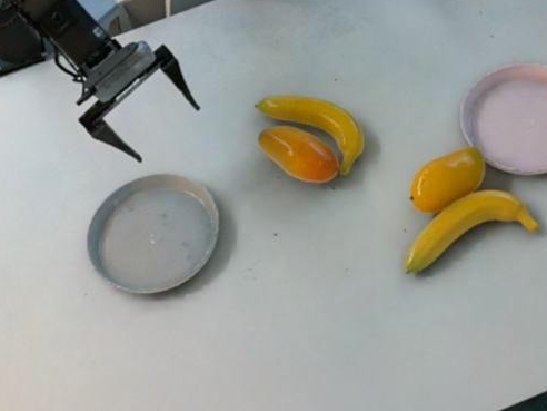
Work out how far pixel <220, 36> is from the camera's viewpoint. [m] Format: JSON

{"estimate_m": 1.54}

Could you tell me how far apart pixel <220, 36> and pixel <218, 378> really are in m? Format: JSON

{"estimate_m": 0.56}

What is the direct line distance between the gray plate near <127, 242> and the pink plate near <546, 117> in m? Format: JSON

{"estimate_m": 0.61}

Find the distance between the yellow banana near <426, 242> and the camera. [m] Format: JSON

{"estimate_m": 1.25}

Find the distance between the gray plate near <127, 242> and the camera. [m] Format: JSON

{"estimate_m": 1.37}

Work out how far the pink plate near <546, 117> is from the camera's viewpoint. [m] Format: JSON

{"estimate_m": 1.35}

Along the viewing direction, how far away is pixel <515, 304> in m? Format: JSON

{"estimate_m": 1.22}

